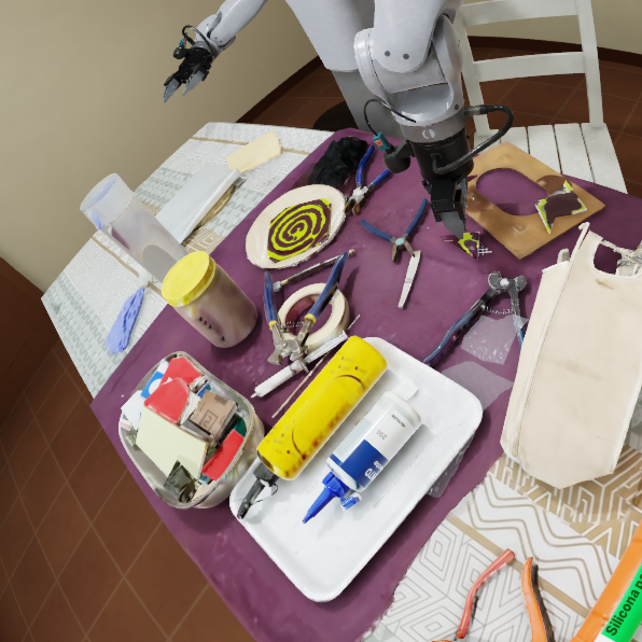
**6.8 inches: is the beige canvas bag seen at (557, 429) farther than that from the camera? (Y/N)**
Y

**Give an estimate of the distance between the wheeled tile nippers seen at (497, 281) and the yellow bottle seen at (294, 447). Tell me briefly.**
Estimated: 12.7 inches.

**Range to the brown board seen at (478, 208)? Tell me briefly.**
I'd estimate 26.6 inches.

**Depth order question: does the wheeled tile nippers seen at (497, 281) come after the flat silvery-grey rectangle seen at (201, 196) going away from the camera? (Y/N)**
N

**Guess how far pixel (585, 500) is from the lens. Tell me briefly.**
It's 15.4 inches away.

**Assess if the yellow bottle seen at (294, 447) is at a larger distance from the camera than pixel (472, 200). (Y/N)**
N

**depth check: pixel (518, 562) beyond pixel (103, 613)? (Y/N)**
N

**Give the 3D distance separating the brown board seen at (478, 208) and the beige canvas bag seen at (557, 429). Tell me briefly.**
roughly 15.7 inches

